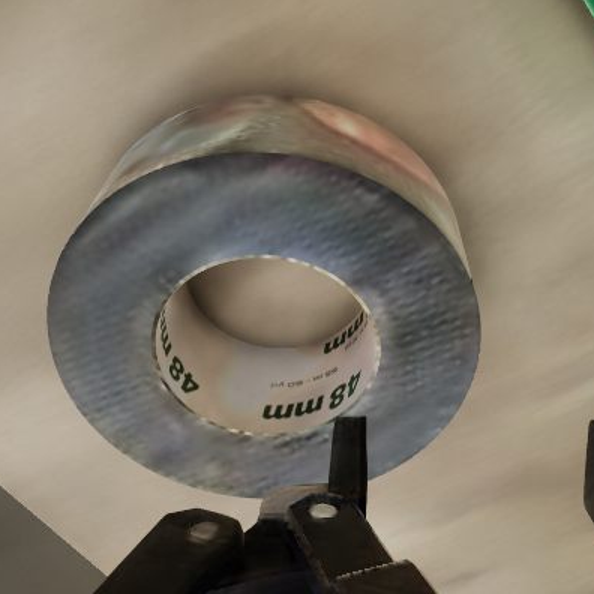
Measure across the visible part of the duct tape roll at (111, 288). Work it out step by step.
Actual size ≈ 13.2 cm
Edge pixels: (48, 332), (466, 260)
Apparent size = √((466 − 48)² + (332 − 260)²) = 424 px
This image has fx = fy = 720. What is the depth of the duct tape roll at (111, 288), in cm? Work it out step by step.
Depth = focal length × actual size / apparent size = 720 × 13.2 / 424 = 22.4 cm
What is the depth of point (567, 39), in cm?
22.9
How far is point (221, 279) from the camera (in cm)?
27.4
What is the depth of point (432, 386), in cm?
24.0
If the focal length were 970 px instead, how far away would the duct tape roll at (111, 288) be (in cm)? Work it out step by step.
Depth = focal length × actual size / apparent size = 970 × 13.2 / 424 = 30.2 cm
